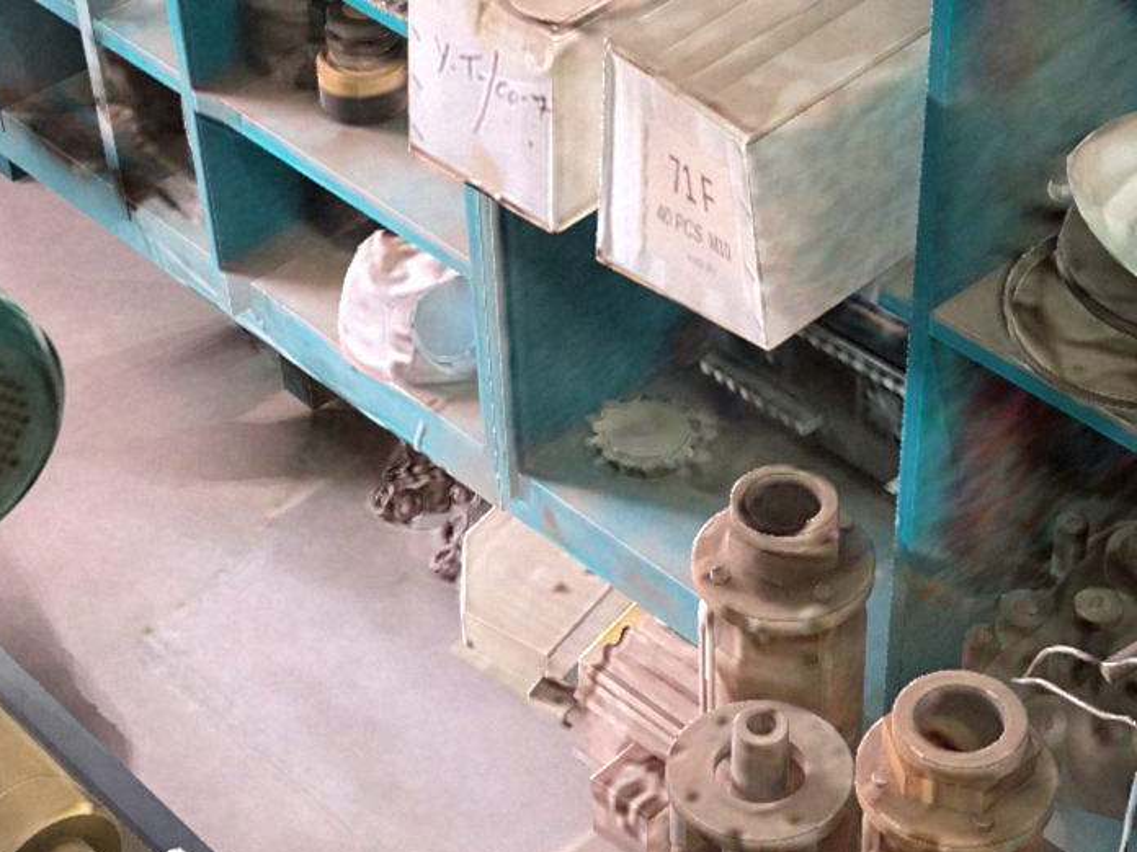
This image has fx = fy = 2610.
Operator: How do the pump at pixel <770, 839> and the toothed disc at pixel <652, 452> compare, which is closer to the camera? Tell me briefly.
Robot: The nearer one is the pump.
Operator: Tell me if the toothed disc at pixel <652, 452> would slide into a 0.1 feet opening without touching the sides.
Robot: no
Operator: Find the distance between the toothed disc at pixel <652, 452> and the pump at pixel <770, 839>. Tell me briefly.
Robot: Roughly 1.8 feet in a straight line.
